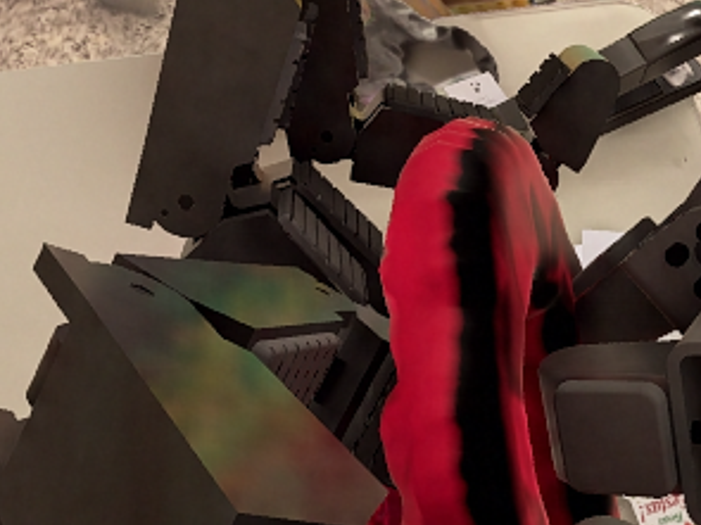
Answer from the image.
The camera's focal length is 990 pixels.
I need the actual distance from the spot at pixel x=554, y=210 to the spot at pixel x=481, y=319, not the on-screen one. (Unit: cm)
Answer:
5.1
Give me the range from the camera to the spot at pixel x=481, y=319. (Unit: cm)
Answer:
14.0
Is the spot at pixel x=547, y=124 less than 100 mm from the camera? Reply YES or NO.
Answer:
NO
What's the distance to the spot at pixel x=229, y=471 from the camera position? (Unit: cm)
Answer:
7.9
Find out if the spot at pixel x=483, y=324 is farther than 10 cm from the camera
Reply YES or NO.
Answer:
YES
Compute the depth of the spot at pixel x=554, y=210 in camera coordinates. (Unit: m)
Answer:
0.184
